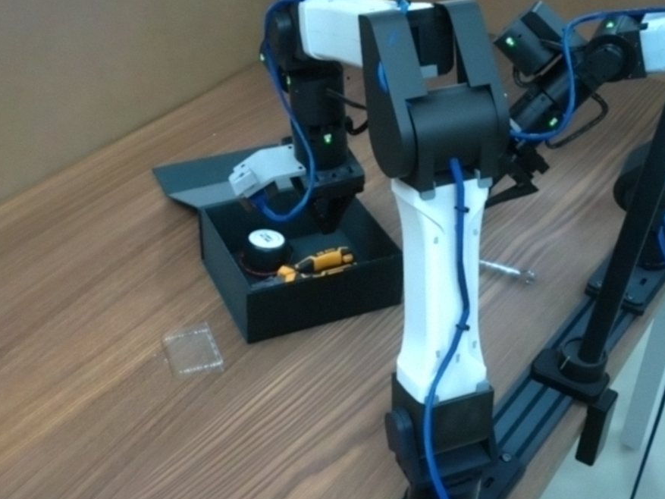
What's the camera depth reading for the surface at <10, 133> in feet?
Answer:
Approx. 4.4 ft.
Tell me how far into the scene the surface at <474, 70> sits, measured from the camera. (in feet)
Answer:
Approx. 2.4 ft.
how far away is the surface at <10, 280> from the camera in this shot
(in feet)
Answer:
Approx. 4.0 ft.
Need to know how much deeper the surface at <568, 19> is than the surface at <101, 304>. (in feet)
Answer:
Approx. 1.9 ft.
